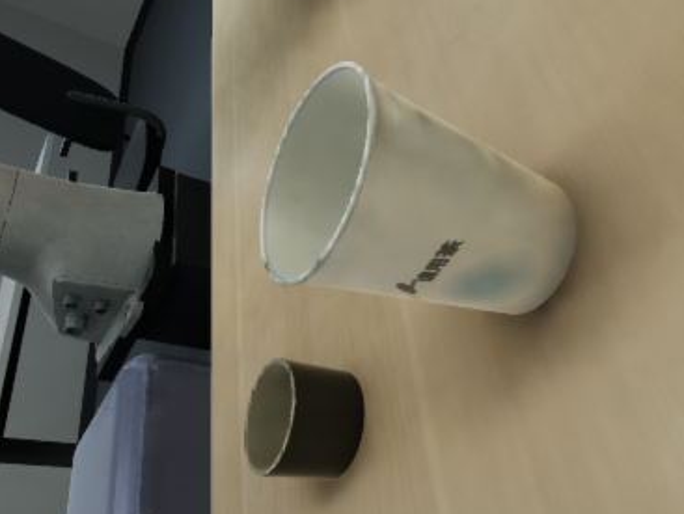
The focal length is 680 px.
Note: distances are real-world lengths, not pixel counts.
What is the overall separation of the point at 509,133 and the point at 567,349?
0.339ft

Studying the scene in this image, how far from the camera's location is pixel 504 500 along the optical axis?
9.32 inches

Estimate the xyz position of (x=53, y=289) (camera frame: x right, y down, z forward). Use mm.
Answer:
(-295, 34, 749)

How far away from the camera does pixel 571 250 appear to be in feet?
0.772

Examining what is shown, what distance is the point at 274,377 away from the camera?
0.359 metres

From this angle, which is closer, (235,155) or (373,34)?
(373,34)

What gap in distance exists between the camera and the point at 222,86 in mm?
737

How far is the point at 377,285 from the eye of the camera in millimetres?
216

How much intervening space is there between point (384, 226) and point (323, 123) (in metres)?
0.067

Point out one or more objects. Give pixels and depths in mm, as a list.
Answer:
- white paper cup [433,196]: 201 mm
- small cup [291,434]: 312 mm

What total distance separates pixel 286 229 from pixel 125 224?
1.789 feet

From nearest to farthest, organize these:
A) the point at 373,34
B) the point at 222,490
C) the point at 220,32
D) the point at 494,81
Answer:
the point at 494,81
the point at 373,34
the point at 222,490
the point at 220,32

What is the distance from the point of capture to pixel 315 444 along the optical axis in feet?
1.045

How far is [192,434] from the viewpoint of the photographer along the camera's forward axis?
2.122ft

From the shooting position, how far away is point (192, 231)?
77.7 cm

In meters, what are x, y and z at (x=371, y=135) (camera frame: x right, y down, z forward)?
(0.009, -0.033, 0.188)

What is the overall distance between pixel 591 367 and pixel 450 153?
85 millimetres

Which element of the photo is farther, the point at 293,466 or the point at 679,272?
the point at 293,466
